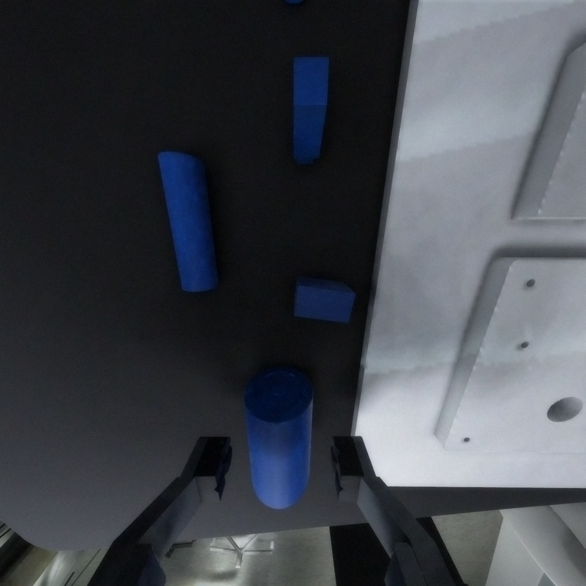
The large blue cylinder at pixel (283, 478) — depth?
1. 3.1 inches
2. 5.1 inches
1
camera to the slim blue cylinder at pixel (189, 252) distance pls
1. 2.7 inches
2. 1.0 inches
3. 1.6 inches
1
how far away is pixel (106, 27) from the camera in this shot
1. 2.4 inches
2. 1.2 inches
1
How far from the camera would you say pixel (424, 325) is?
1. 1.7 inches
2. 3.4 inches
2
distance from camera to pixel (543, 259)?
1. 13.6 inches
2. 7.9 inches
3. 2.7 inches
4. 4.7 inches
3
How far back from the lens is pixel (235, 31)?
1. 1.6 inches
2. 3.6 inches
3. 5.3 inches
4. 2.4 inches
4
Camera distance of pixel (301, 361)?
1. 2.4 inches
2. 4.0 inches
2
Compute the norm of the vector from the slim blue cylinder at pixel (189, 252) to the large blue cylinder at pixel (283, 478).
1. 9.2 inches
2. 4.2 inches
2
